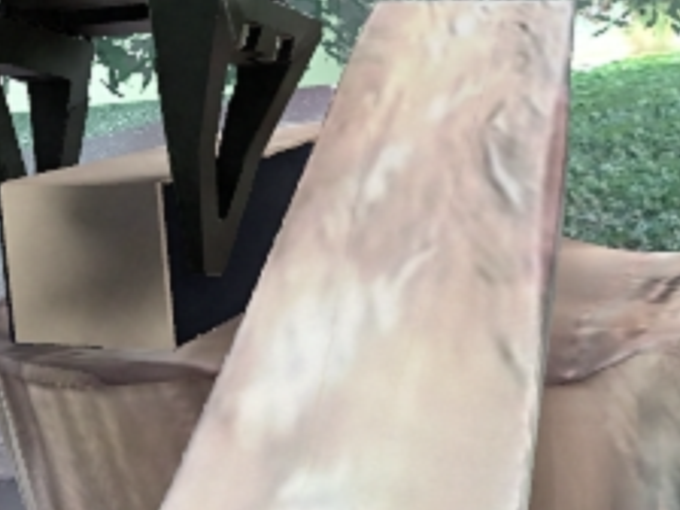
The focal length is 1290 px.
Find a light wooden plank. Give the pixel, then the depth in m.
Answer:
(429,268), 0.324 m

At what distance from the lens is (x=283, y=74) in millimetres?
362

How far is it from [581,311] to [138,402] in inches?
4.79

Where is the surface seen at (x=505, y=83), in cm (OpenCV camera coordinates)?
(5.1, -5.3, 40.5)

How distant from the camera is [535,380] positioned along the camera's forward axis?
288 millimetres

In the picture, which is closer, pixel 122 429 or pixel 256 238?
pixel 122 429

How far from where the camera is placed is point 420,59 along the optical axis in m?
0.424

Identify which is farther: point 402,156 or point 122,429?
point 402,156

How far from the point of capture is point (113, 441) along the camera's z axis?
326mm

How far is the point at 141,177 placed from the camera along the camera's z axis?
1.107 feet

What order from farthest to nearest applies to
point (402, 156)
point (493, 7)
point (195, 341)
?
point (493, 7) → point (402, 156) → point (195, 341)

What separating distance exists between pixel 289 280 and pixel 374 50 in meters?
0.136

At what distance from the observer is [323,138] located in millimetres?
384

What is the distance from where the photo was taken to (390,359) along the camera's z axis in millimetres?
295

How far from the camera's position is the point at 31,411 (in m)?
0.341

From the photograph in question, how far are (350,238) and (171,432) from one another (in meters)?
0.069

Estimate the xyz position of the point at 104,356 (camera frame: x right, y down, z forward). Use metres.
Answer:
(-0.062, 0.027, 0.337)
